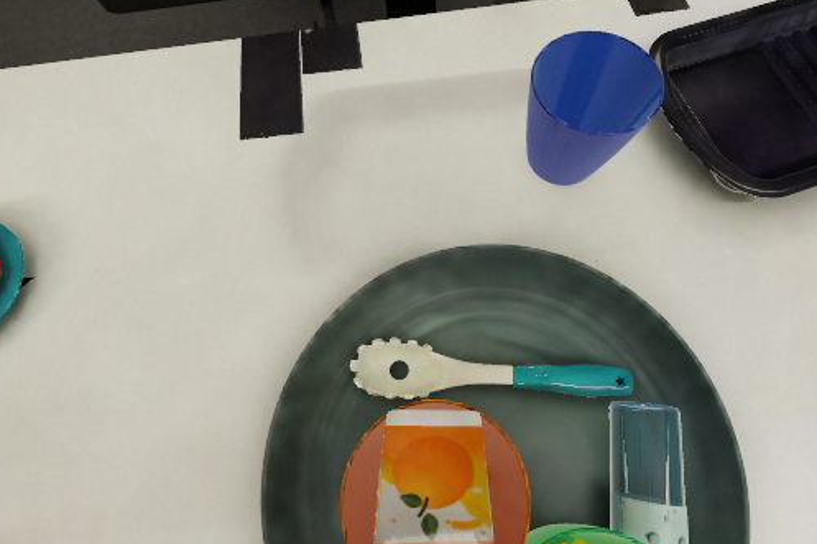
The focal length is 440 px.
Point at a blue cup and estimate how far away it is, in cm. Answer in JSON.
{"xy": [589, 89], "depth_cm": 30.5}
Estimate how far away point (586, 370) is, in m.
0.263
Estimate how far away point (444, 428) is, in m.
0.176
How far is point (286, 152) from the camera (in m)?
0.336
